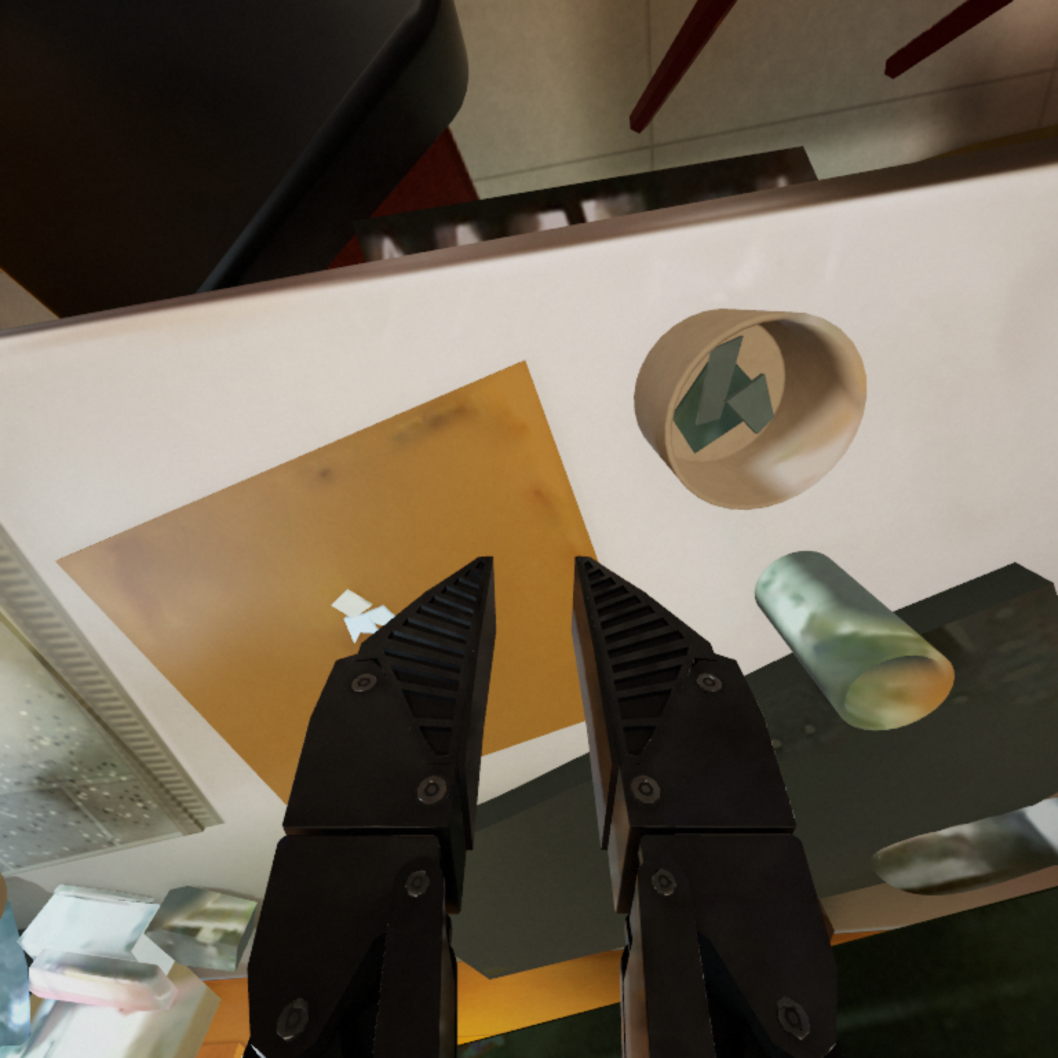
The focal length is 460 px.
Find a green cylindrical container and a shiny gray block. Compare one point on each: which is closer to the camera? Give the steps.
Green cylindrical container: pixel (801, 606), depth ~ 18.3 cm
Shiny gray block: pixel (215, 938), depth ~ 31.6 cm
Comparison: 18.3 < 31.6
Closer to the camera: green cylindrical container
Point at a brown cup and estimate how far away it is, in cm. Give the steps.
Pixel: (834, 400)
Edges: (750, 310), (750, 509)
Size in pixels = 509 - 310 = 199 px
Physical size ~ 5.9 cm
Depth = focal length * physical size / size in pixels = 460 * 5.9 / 199 = 13.6 cm
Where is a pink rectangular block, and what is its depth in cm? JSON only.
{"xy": [115, 977], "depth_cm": 31.5}
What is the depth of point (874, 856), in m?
0.282
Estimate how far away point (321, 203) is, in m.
0.539
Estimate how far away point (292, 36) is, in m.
0.432
